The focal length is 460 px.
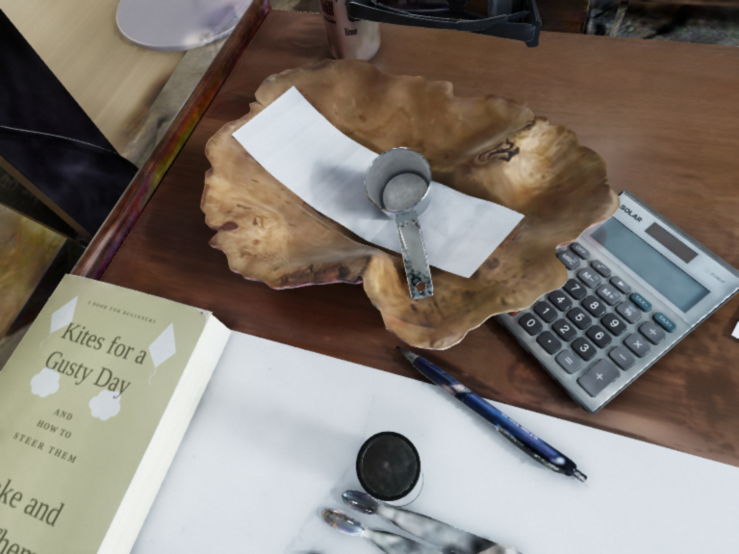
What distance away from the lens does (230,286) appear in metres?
0.38

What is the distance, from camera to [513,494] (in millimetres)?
282

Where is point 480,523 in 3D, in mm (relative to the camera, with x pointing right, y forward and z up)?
(68, 277, -150)

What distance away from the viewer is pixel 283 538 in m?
0.28

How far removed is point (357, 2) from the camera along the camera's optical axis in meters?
0.33

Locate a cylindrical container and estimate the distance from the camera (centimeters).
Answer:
(388, 453), 22.6 centimeters

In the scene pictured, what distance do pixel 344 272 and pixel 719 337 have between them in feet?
0.85

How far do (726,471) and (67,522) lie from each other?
0.40 metres

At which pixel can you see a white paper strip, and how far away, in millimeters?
(327,175), 400 millimeters

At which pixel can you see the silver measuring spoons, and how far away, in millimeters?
[445, 535], 272 millimeters

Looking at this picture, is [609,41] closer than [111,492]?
No

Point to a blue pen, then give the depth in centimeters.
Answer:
(491,415), 29.5 centimeters

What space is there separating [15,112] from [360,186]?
14.75 inches

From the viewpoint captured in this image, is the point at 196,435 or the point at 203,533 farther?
the point at 196,435

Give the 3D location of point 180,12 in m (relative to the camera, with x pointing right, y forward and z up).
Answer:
(-0.528, 1.271, 0.737)

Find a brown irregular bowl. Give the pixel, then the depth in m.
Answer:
[516, 162], 0.350 m

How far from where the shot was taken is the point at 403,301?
313 millimetres

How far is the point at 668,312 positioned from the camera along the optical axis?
30.9 cm

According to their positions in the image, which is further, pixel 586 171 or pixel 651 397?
pixel 586 171

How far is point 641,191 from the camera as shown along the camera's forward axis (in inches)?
14.71

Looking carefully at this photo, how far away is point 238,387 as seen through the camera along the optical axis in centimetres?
33.5

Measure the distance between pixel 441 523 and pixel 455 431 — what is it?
0.06m
